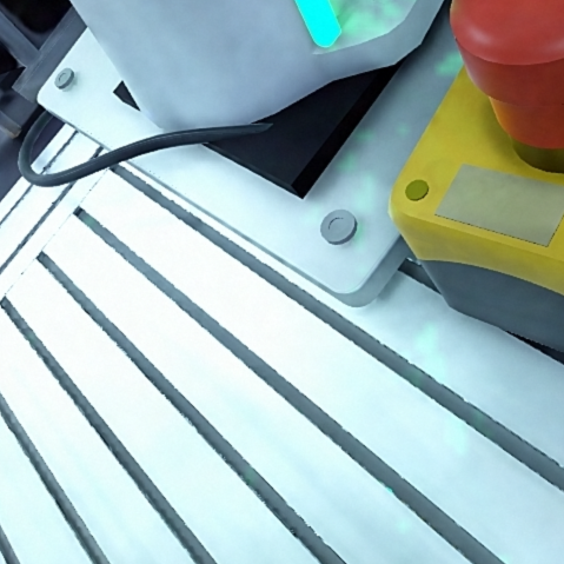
Operator: what is distance of the surface at 78,257 to the camera
Robot: 31.4 cm from the camera.
Operator: Along the viewing direction, how far away is the surface at 397,221?
Robot: The depth is 15.8 cm.
Operator: If you stretched a string from the surface at 144,431 straight to the surface at 19,456, how long would it be?
Robot: Roughly 6.8 cm.
Operator: Depth reading at the surface at 144,431?
Robot: That's 24.4 cm.
Operator: Estimate depth: the surface at 158,210.
Robot: Maybe 29.9 cm.
Operator: Which has the larger distance to the camera, the surface at 337,333 or the surface at 93,349?
Robot: It would be the surface at 93,349.
Operator: I'd like the distance from the camera to the surface at 19,456.
Robot: Close to 27.1 cm.
